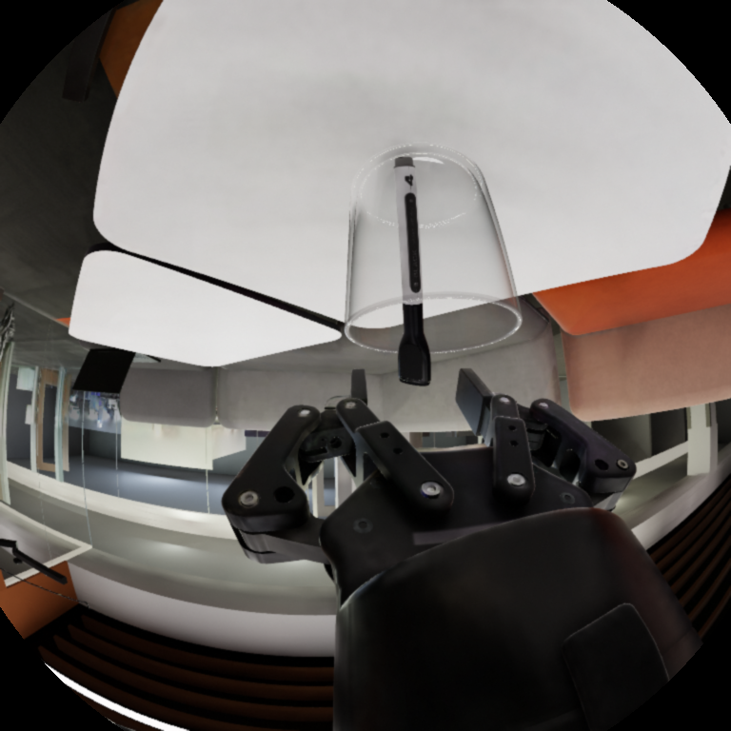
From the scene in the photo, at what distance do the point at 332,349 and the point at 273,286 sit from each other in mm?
944

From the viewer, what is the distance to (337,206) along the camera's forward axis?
6.62 inches

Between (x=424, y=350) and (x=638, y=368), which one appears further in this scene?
(x=638, y=368)

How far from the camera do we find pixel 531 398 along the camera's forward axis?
107.3cm

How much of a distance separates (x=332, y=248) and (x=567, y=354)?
3.797 ft

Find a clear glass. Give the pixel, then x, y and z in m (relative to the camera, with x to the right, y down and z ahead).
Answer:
[430,244], at (0.023, -0.044, 0.101)

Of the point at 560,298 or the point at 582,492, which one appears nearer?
the point at 582,492

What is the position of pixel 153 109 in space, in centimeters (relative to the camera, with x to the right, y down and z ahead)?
(-9.6, -11.6, 7.7)

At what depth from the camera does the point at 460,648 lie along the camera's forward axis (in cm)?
2.5

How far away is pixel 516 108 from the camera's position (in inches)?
3.46

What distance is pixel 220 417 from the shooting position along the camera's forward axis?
156.9cm

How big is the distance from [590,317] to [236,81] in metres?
1.054

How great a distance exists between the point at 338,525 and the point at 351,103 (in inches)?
6.14

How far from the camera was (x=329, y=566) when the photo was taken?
0.071 meters

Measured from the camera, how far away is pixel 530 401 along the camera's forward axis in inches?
42.34

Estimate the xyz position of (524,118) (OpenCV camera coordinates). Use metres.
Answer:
(0.074, -0.114, 0.093)

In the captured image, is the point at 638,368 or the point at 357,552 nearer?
the point at 357,552

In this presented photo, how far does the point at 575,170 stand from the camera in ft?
0.381
